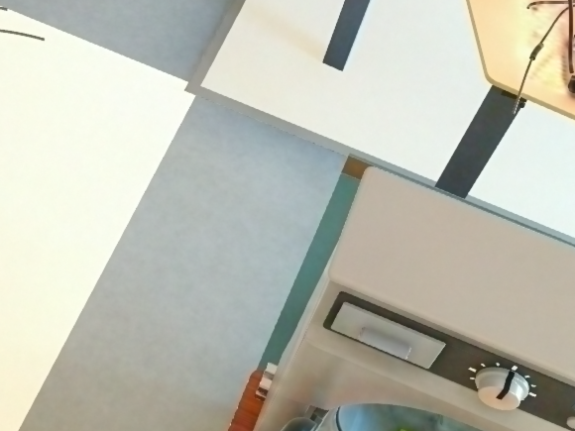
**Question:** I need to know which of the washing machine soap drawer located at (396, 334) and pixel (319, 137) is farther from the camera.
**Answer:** pixel (319, 137)

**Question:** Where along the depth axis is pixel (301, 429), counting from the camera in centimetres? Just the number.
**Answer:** 119

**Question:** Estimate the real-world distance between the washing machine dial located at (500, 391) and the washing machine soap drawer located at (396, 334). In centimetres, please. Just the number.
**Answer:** 11

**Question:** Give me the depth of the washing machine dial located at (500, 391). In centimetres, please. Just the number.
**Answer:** 112

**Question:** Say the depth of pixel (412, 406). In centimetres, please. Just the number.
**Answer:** 120

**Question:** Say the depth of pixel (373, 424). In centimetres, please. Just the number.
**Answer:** 143

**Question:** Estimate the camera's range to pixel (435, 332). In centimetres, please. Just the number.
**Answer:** 111

